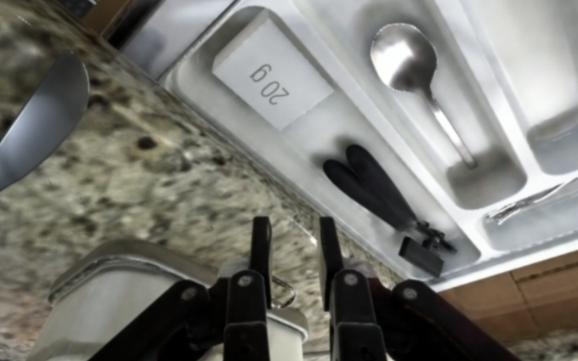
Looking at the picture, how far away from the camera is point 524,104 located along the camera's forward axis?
277mm

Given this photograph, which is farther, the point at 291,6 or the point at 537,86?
the point at 537,86

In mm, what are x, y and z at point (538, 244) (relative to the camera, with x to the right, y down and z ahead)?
(250, 64, 360)

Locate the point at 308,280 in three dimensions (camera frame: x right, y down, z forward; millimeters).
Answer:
(14, 73, 256)

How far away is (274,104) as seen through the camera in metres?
0.248

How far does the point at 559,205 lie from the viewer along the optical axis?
0.359 metres

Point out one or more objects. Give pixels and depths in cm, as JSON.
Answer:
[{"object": "lid", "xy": [168, 258], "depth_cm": 21.5}, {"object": "black handled utensil", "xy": [374, 187], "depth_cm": 31.5}, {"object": "teaspoon", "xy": [410, 52], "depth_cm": 24.1}, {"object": "table knife", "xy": [45, 105], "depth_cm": 14.1}]

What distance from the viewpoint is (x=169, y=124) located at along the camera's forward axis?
16.2cm

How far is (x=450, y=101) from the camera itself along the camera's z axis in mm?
274

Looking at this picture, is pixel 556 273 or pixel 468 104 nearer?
pixel 468 104

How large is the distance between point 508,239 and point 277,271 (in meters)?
0.271

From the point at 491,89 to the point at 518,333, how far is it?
38.1 centimetres

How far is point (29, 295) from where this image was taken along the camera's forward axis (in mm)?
270

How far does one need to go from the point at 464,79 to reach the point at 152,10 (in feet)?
0.701

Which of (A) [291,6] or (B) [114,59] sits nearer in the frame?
(B) [114,59]

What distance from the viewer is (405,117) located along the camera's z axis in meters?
0.281

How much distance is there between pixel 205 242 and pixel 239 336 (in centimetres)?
13.2

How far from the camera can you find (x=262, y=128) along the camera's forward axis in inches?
11.09
